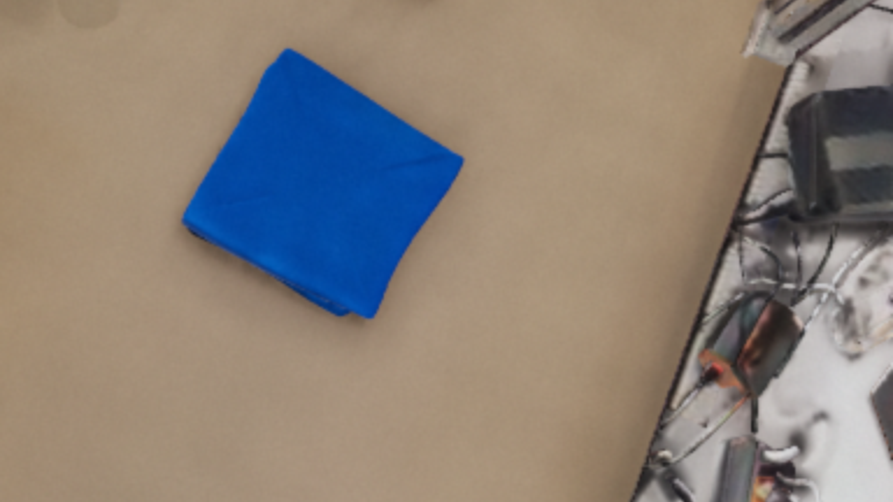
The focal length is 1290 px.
the blue folded cloth width across - 7.1 inches.
measured depth of the blue folded cloth - 43.7 inches.
